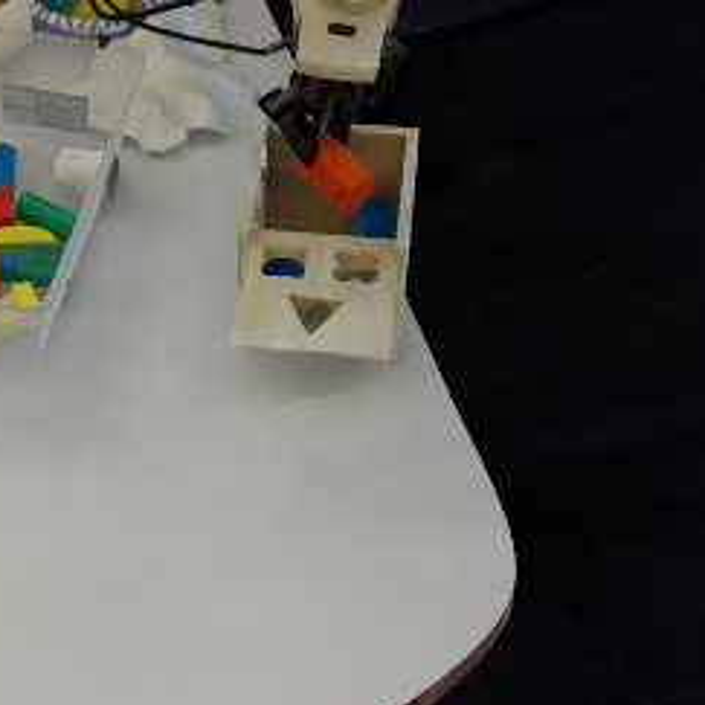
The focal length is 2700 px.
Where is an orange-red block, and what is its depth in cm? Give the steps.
Location: (340, 184)
Endpoints: (316, 154), (365, 202)
Span in the image = √((365 − 316)² + (202 − 154)²) = 69 px
True span ≈ 5.8 cm
Distance = focal length × true span ÷ span in the image = 2700 × 5.8 ÷ 69 = 227.0 cm
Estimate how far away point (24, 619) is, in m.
2.190
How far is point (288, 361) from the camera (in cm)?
234.8
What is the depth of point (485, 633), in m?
2.155
